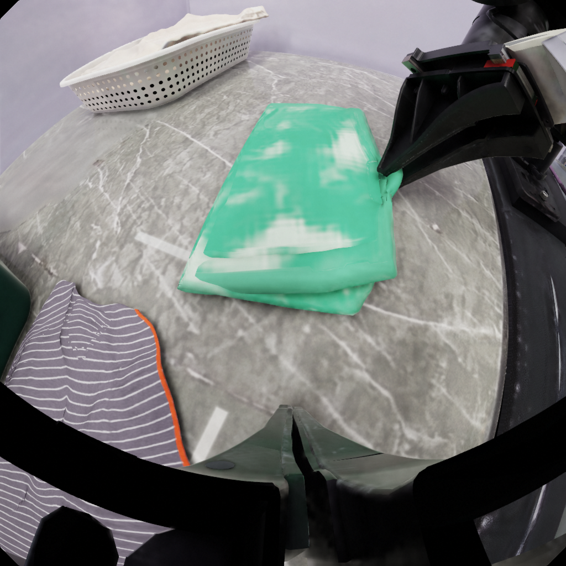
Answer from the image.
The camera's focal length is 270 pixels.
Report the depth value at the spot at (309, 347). 5.7 in
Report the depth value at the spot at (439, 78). 4.6 in
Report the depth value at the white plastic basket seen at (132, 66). 7.9 in
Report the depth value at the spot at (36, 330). 5.2 in
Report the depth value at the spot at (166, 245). 6.9 in
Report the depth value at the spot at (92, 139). 10.2 in
